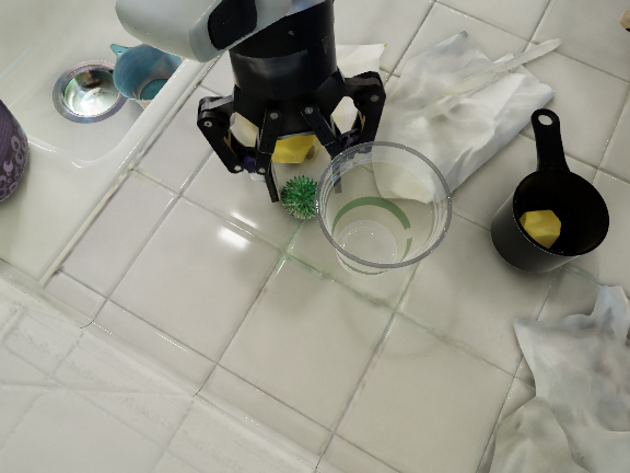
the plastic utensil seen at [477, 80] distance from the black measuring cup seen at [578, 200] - 6.4 in
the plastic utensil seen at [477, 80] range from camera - 19.3 in
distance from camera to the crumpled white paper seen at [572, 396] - 14.8 in
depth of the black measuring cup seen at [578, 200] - 16.1 in
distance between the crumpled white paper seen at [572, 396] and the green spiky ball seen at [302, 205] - 10.5 in
